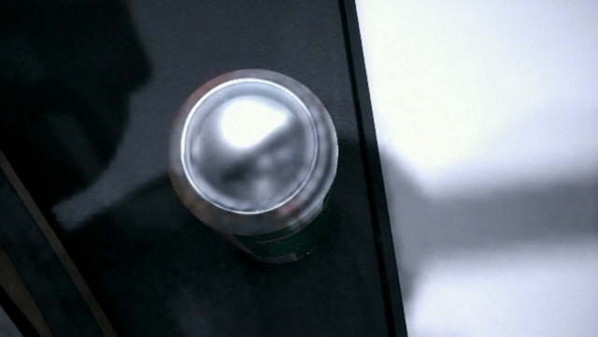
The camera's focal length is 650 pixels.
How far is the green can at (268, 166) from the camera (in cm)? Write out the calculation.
True size ~ 5.1 cm
Edge pixels: (166, 155), (335, 174)
Size in pixels = sqrt((335 - 166)**2 + (174 - 155)**2) = 170 px
Distance from the camera = focal length * true size / size in pixels = 650 * 5.1 / 170 = 19.5 cm
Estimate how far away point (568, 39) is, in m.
0.342
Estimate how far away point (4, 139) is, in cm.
33.4
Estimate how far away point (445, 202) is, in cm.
32.6
